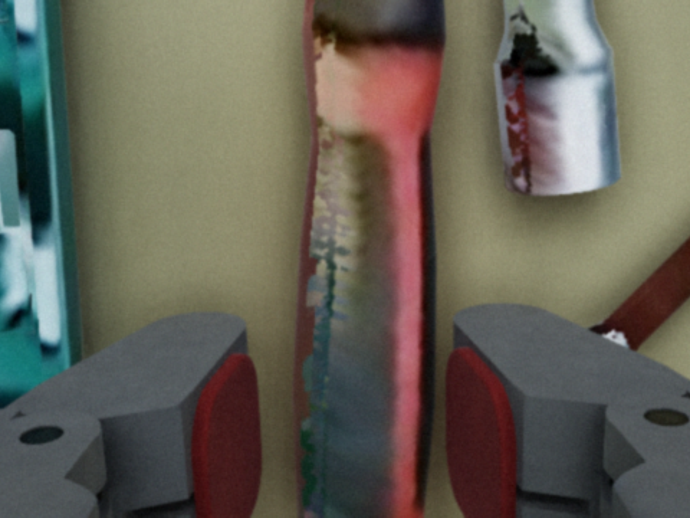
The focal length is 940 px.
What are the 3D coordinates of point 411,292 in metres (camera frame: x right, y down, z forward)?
(0.012, 0.006, 0.174)

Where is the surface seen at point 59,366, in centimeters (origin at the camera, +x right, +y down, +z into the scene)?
(-5.3, 2.0, 17.6)

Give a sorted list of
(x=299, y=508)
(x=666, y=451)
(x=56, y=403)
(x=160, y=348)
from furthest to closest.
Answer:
(x=299, y=508) > (x=160, y=348) > (x=56, y=403) > (x=666, y=451)

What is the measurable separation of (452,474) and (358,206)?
0.052 meters

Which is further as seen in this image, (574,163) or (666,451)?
(574,163)

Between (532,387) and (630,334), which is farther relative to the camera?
(630,334)

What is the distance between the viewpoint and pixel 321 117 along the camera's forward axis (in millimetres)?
172

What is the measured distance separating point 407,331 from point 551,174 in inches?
1.56

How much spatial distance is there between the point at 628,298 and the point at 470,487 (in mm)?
60

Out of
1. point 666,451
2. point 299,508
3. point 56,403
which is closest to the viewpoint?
point 666,451

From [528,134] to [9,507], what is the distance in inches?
4.40

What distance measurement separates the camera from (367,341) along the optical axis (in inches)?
6.81

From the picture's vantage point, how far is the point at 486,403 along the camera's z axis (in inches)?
5.94

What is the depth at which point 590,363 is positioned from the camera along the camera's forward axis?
0.153 meters

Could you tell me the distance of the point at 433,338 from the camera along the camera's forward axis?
0.182m

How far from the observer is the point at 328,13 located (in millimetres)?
166

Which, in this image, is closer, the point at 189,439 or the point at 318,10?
the point at 189,439

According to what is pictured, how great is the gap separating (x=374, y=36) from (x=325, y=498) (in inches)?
3.41

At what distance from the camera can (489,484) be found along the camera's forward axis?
153 mm

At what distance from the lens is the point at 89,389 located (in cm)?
14.9

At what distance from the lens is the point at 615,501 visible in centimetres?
11.2

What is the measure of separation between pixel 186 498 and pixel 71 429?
0.024 meters

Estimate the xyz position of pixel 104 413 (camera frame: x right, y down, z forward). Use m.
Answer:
(-0.036, 0.023, 0.140)
